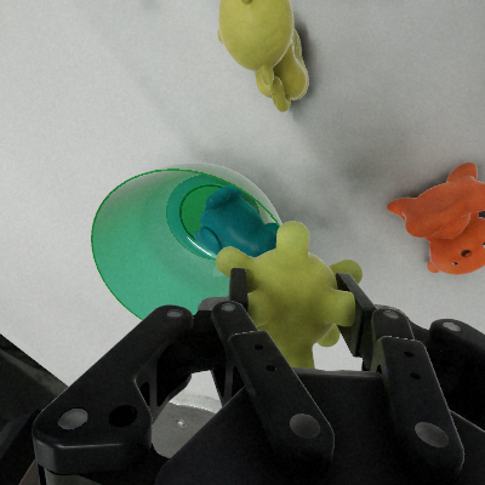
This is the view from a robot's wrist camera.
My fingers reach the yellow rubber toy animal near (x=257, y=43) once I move 1.5 centimeters to the left, 11.4 centimeters up and 4.3 centimeters forward.
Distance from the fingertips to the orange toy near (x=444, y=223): 14.1 centimeters.
